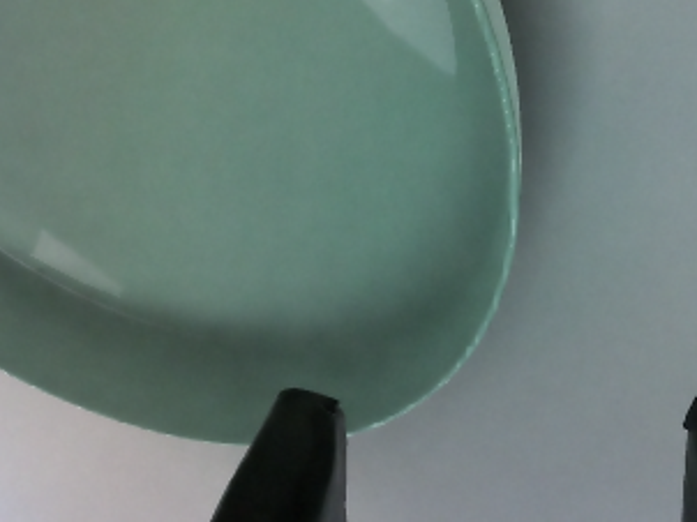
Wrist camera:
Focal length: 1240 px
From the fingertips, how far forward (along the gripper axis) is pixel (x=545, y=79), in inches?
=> 3.3 inches
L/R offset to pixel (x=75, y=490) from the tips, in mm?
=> 120 millimeters to the left
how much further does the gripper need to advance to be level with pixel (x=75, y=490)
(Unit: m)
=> 0.138 meters
